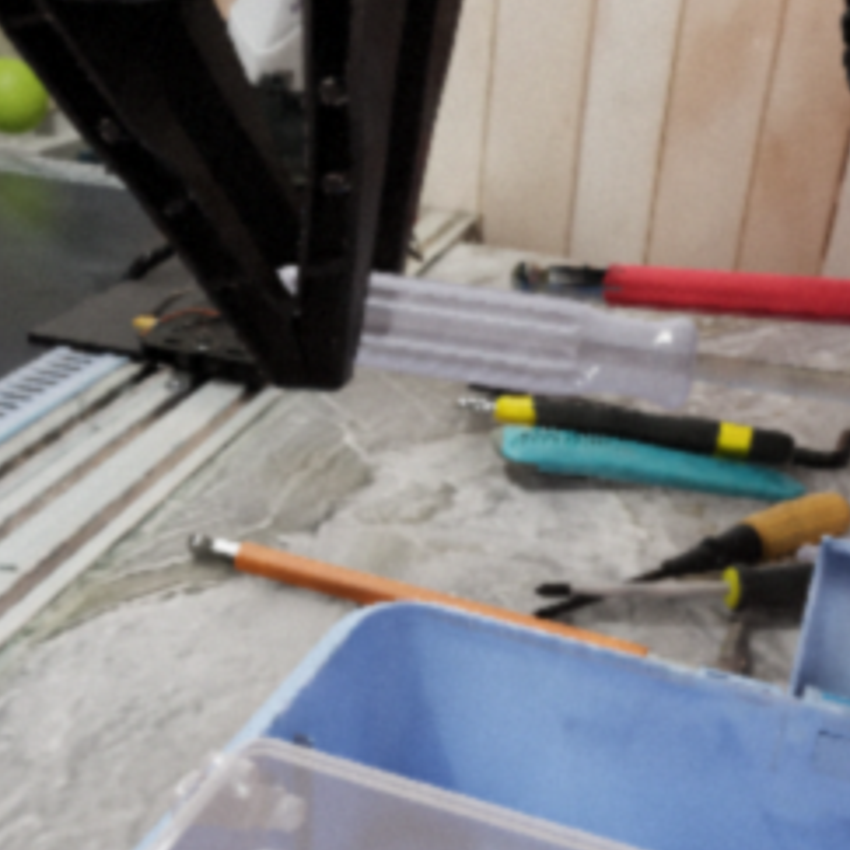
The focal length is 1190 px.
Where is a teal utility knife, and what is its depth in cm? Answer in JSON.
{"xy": [543, 442], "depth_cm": 54.1}
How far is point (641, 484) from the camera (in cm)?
54.8
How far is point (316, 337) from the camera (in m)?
0.186
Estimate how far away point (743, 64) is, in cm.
89.1
